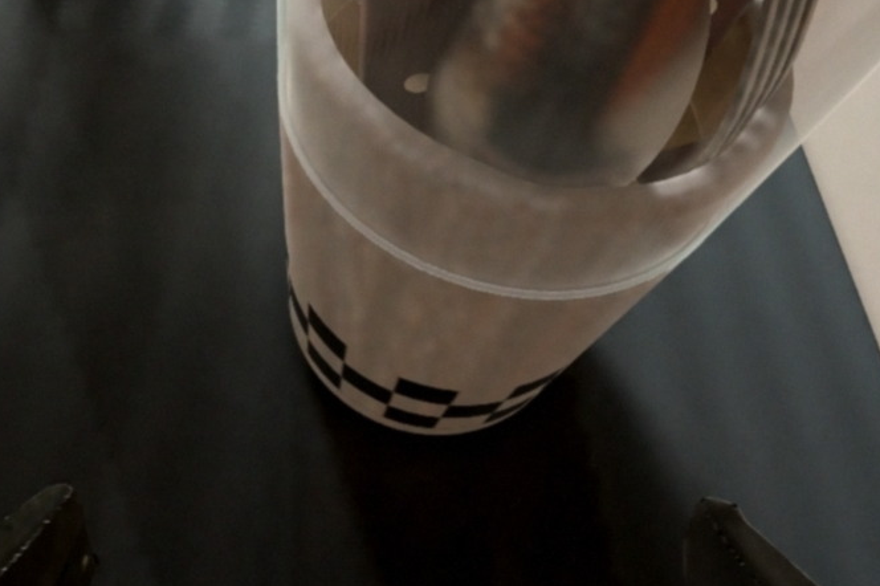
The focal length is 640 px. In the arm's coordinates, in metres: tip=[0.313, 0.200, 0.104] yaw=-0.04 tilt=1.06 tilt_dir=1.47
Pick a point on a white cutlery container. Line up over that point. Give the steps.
White cutlery container: at (423, 346)
Where the gripper would land: (343, 567)
Gap right in the picture ≈ 0.012 m
Gap up in the picture ≈ 0.044 m
Picture right, in the arm's axes = (cos(yaw), sin(yaw)) = (cos(-0.04), sin(-0.04)) = (0.999, -0.040)
Picture up, in the arm's axes = (-sin(yaw), cos(yaw)) = (0.040, 0.999)
Move = gap right × picture right + gap up × picture up = 0.012 × (0.999, -0.040) + 0.044 × (0.040, 0.999) = (0.014, 0.043) m
Target = tip + move = (0.313, 0.200) + (0.014, 0.043) = (0.327, 0.243) m
Length of the move = √(0.014² + 0.043²) = 0.045 m
Already lined up (within 0.02 m)? 0.045 ≥ 0.02, so no
